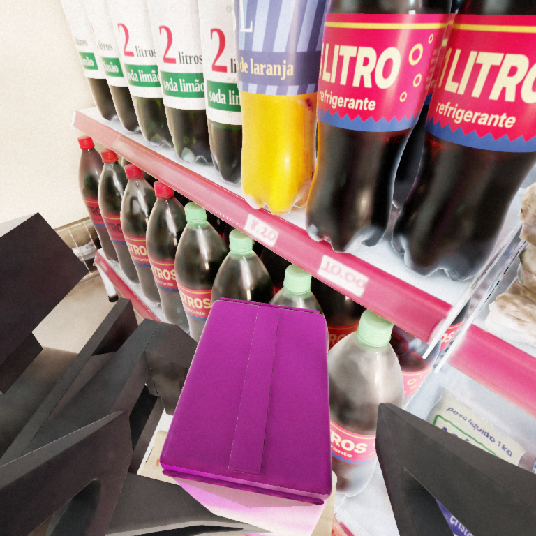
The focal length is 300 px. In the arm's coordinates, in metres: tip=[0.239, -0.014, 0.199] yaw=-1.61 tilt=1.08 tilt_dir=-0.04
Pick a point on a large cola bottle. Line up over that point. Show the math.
Large cola bottle: at (353, 142)
Going straight down, the gripper lands at: (259, 528)
Gap right in the picture ≈ 0.069 m
Gap up in the picture ≈ 0.201 m
Picture right, in the arm's axes = (cos(yaw), sin(yaw)) = (cos(-1.61), sin(-1.61)) = (-0.039, -0.999)
Picture up, in the arm's axes = (-sin(yaw), cos(yaw)) = (0.999, -0.039)
Move = gap right × picture right + gap up × picture up = 0.069 × (-0.039, -0.999) + 0.201 × (0.999, -0.039) = (0.198, -0.077) m
Goal = tip + move = (0.239, -0.014) + (0.198, -0.077) = (0.437, -0.091) m
Length of the move = √(0.198² + (-0.077)²) = 0.212 m
Lined up before moving (within 0.02 m)? 0.212 ≥ 0.02, so no
